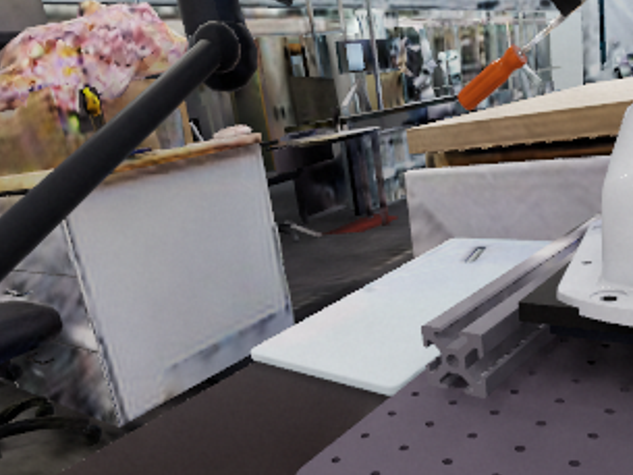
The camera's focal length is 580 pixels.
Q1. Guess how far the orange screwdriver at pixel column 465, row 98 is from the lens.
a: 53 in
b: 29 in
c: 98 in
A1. b

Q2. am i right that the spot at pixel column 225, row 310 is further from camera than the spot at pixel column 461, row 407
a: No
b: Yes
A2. b

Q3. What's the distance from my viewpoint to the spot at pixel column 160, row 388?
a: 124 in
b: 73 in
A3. b

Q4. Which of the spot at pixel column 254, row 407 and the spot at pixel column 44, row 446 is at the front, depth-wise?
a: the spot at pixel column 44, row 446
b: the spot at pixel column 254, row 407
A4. b

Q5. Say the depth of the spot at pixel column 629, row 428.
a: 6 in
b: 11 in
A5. b

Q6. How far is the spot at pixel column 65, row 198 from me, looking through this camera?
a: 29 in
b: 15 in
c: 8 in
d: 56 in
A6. b

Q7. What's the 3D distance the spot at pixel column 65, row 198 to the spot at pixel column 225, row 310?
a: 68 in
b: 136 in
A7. a

